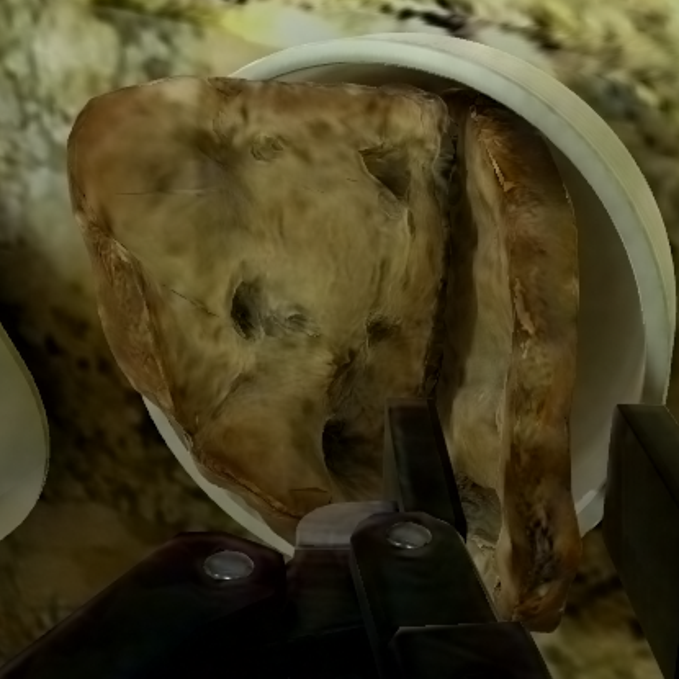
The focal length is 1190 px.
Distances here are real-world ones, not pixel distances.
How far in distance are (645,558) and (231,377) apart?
0.242 feet

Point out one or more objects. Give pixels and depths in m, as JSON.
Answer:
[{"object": "bread slice", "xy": [287, 375], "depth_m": 0.198}]

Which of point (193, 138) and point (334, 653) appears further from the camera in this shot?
point (193, 138)

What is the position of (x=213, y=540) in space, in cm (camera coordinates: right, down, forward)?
(-1.3, 2.0, 12.2)

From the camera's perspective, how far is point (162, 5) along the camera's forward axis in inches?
10.90

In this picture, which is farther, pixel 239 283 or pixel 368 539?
pixel 239 283

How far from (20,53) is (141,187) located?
13.1 cm

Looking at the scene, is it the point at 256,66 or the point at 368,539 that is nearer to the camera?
the point at 368,539

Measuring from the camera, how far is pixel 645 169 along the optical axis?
250 millimetres

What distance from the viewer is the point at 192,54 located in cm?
27.9

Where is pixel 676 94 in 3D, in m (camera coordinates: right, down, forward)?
(0.069, -0.050, 0.243)

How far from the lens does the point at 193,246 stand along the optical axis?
0.19 metres

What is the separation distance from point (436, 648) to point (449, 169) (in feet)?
0.46

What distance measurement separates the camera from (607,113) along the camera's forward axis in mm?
249

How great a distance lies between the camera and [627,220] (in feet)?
0.64

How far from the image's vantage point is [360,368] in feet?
0.69

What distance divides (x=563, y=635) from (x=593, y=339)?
8.3 cm

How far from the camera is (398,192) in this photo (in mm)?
210
